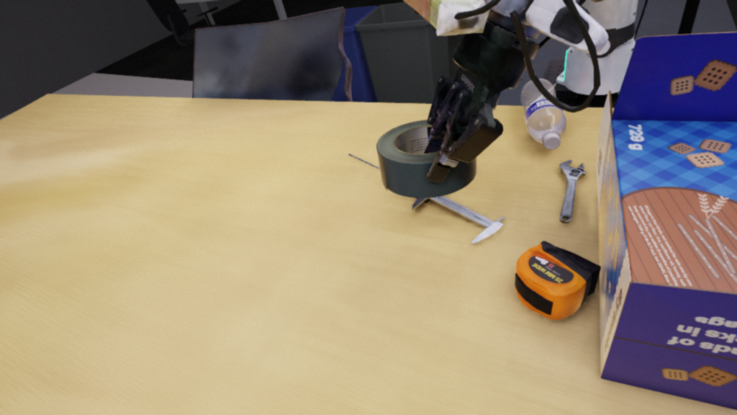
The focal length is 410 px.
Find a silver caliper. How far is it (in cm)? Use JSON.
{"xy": [492, 229], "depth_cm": 61.0}
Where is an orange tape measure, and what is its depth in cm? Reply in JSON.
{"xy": [548, 284], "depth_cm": 45.9}
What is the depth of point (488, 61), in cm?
39.4
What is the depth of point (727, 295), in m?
0.293
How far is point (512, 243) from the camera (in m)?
0.586
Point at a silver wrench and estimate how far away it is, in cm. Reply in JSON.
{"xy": [567, 173], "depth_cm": 66.1}
